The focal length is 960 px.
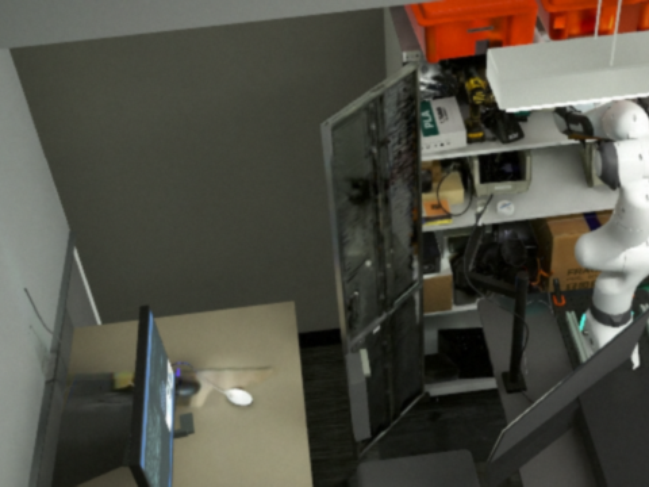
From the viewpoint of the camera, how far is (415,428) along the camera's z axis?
409.3cm

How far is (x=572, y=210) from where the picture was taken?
3459 millimetres

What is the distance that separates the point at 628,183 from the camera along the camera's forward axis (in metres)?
2.429

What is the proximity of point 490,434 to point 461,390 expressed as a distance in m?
0.225

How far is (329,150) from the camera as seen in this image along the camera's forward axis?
278.9 cm

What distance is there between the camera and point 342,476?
155.15 inches

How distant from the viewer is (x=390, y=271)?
3.351 m

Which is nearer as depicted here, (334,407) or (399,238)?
(399,238)

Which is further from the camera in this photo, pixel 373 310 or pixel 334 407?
pixel 334 407

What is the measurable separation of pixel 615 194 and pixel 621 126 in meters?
1.103

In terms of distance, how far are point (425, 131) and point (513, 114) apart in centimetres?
31.7

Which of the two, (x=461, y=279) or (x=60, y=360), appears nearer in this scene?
(x=461, y=279)

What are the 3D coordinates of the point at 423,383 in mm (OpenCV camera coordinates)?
(408, 574, 3940)

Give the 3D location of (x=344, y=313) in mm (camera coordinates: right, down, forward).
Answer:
(66, 234, 3235)

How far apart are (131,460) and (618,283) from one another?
1.428 meters

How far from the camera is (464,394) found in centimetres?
420.7

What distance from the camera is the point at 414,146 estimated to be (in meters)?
3.149
